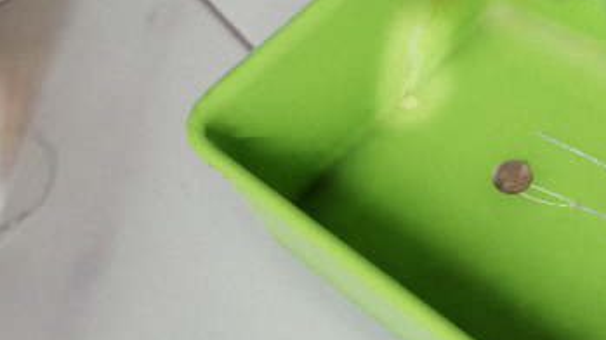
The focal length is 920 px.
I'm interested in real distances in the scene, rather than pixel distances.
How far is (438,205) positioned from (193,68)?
0.109m

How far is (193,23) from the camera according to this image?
1.097 feet

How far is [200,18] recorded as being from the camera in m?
0.335

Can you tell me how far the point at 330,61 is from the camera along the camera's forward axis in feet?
0.835

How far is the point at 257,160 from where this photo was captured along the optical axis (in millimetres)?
252

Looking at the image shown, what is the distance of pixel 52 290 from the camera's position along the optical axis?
278 millimetres

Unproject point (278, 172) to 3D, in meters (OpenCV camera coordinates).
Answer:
(-0.007, 0.001, 0.260)

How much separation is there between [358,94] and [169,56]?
89 millimetres

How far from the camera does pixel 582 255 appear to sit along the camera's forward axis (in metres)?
0.236

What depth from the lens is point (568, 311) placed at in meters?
0.228

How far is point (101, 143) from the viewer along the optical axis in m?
0.310

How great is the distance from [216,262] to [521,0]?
125 millimetres

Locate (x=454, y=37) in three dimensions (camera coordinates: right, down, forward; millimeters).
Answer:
(48, -42, 286)

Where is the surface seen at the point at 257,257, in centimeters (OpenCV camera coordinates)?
(-1.3, 2.5, 26.6)

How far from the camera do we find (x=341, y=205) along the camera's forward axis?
265 millimetres

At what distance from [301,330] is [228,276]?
0.095 feet
